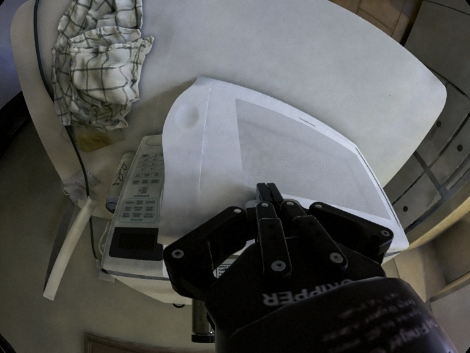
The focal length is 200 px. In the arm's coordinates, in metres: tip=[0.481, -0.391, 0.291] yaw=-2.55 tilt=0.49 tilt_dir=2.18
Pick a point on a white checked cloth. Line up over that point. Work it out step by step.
White checked cloth: at (109, 44)
Going straight down, the gripper lands at: (241, 80)
Error right in the image ≈ -0.236 m
Error up in the image ≈ 0.104 m
Image right, in the arm's axes = (cos(yaw), sin(yaw)) = (cos(-2.55), sin(-2.55)) = (-0.830, -0.558)
Image up, in the arm's axes = (-sin(yaw), cos(yaw)) = (0.558, -0.830)
Move = error right · image right + error up · image up = -0.236 · (-0.830, -0.558) + 0.104 · (0.558, -0.830) = (0.254, 0.045) m
Target = tip + move = (0.481, -0.391) + (0.254, 0.045) = (0.735, -0.346) m
Length of the move = √(0.254² + 0.045²) = 0.258 m
Lined up before moving (within 0.02 m)? 0.258 ≥ 0.02, so no
